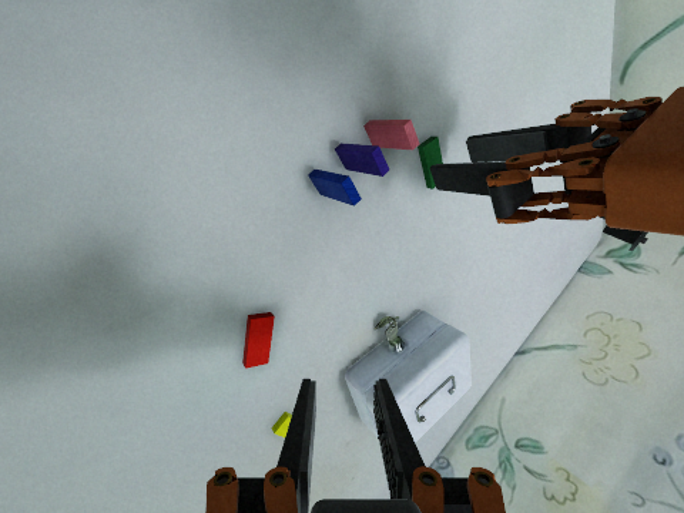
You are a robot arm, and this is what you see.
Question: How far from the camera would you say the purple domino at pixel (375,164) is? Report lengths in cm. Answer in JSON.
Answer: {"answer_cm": 20.5}

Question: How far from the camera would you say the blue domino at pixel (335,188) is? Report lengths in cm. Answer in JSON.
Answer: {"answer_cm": 20.5}

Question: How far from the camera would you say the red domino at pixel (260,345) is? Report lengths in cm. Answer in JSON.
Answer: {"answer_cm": 23.9}

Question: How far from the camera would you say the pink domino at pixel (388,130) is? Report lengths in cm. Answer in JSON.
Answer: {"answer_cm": 22.1}

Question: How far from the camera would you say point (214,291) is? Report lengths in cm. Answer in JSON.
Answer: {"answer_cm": 21.2}

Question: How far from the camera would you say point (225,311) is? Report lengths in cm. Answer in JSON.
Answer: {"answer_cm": 22.2}

